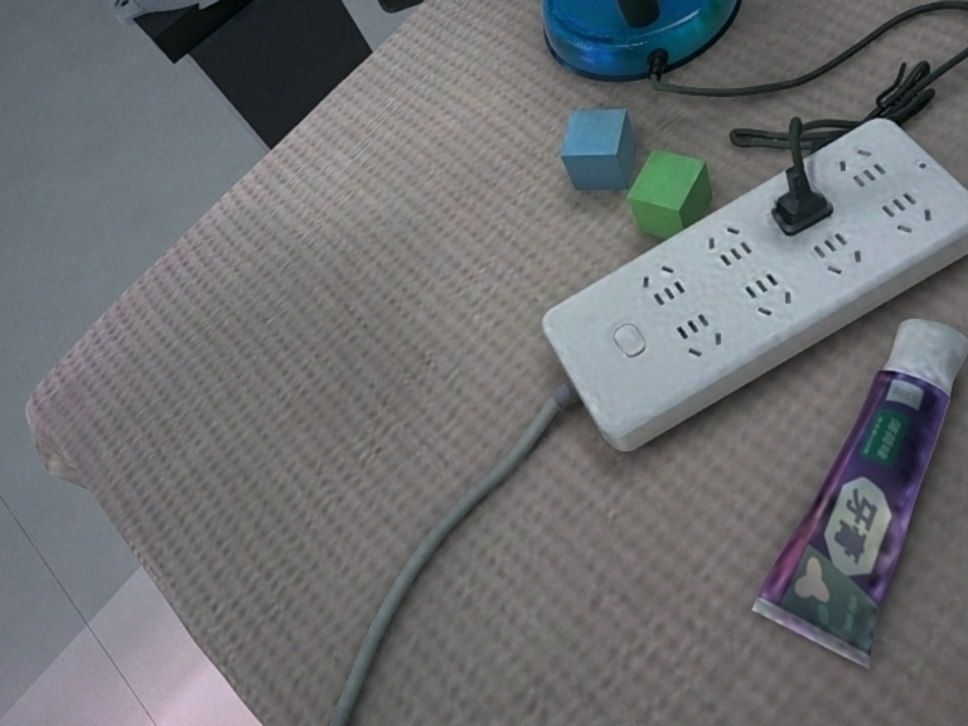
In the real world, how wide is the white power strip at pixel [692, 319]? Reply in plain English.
Approximately 92 mm.
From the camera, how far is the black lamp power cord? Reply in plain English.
It's roughly 495 mm from the lens.
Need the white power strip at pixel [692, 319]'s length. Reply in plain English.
Roughly 238 mm.
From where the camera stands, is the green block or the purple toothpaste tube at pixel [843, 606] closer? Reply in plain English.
Going with the purple toothpaste tube.
